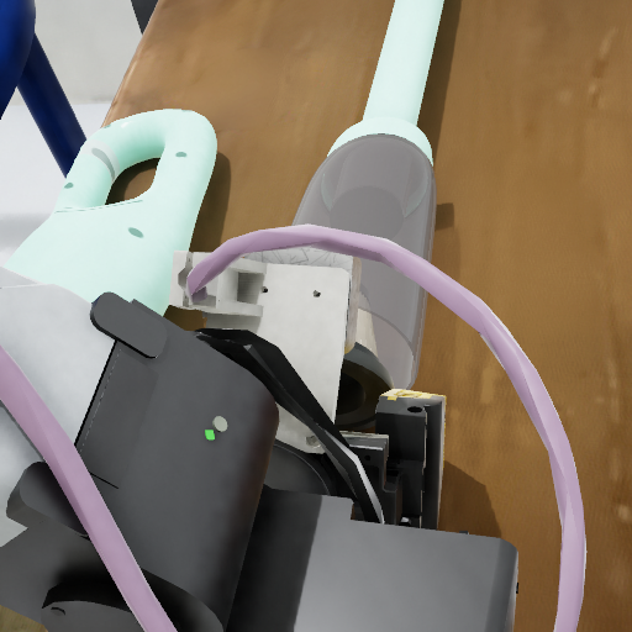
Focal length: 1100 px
Operator: What's farther from the viewpoint: the surface at (x=40, y=572) or the surface at (x=316, y=475)?
Robot: the surface at (x=316, y=475)
Operator: What depth would a depth sensor at the camera report for the surface at (x=290, y=232) in cm?
Robot: 33.4 cm
Operator: I want to know how far the surface at (x=272, y=336) is from the camera. Use cm.
Robot: 40.3 cm
Operator: Could you check if the surface at (x=390, y=441) is closer to the camera than 60 cm? Return a boolean.
Robot: true
Operator: please estimate depth for the surface at (x=512, y=369)
Use cm.
Robot: 27.9 cm
Operator: How far does the camera sit from the surface at (x=365, y=448) in cm?
Robot: 40.8 cm
